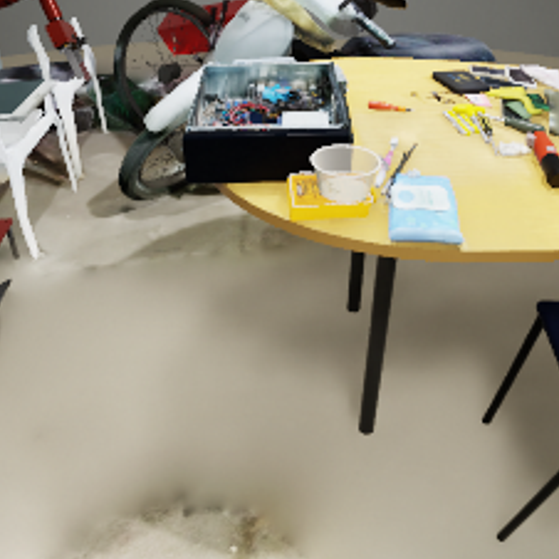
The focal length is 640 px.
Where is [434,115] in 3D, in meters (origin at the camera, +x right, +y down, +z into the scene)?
(0.333, -0.367, 1.355)

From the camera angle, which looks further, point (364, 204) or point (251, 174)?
point (251, 174)

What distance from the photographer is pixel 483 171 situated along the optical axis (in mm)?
1150

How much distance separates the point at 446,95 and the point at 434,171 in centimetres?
41.0

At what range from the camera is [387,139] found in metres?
1.25

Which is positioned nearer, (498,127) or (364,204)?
(364,204)

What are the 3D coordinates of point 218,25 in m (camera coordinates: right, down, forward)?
(-0.249, -0.987, 2.368)

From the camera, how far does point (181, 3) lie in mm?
2449

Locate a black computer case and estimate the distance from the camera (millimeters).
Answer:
[204,137], 1049 millimeters

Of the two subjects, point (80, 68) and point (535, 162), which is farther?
point (80, 68)

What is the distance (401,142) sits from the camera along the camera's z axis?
4.069 ft

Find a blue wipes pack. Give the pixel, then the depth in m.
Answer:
(409, 221), 0.959 m

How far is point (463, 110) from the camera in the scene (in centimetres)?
134.9

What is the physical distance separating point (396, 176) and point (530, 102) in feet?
1.81

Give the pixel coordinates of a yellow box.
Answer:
(310, 206)

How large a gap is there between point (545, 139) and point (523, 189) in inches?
6.22

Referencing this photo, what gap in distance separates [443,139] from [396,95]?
24.5 cm

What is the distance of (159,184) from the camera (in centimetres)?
237.2

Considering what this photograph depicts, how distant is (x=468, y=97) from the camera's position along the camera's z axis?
1.44m

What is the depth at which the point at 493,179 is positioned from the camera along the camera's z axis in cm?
112.9
